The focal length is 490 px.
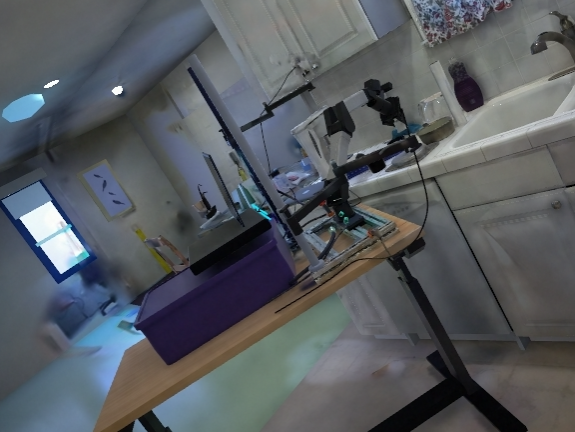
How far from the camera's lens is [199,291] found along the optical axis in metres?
1.540

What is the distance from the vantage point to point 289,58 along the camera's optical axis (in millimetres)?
2374

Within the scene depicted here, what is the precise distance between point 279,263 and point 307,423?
1.185m

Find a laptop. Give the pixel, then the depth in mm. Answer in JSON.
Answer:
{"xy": [200, 256], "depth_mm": 1578}

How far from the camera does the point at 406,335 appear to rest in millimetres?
2467

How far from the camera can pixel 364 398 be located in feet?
7.603

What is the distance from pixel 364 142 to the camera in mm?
2751

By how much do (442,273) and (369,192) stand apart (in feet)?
1.495

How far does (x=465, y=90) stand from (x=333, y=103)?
796 millimetres

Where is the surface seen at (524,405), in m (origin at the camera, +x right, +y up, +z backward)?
(0.869, -0.693, -1.774)

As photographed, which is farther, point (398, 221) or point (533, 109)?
point (533, 109)

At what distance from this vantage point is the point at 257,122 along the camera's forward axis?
216.6 centimetres

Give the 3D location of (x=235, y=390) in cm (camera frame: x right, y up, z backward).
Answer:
(-32.8, -109.5, -309.5)

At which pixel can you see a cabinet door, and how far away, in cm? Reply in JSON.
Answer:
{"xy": [533, 239], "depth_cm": 169.8}

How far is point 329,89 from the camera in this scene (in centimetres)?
271.1

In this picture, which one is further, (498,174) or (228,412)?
(228,412)

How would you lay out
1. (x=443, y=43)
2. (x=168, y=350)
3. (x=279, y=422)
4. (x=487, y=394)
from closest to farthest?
1. (x=168, y=350)
2. (x=487, y=394)
3. (x=443, y=43)
4. (x=279, y=422)

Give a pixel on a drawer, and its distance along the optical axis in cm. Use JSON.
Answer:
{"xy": [507, 179], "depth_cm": 164.3}

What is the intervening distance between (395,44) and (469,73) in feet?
1.246

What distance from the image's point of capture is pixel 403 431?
1857mm
